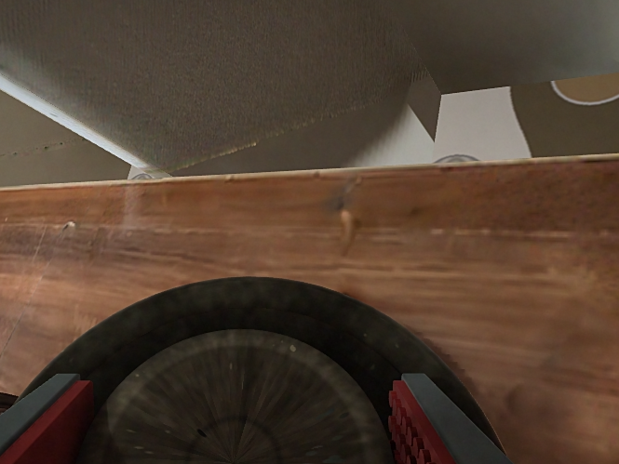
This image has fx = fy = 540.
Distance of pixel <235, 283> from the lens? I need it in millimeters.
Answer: 153 millimeters
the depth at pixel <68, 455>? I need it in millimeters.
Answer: 93 millimeters
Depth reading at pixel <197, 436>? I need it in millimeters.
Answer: 97 millimeters
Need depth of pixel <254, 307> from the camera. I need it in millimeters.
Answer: 147 millimeters
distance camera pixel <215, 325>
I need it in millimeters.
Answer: 137 millimeters
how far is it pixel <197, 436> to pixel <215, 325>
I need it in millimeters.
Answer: 43 millimeters
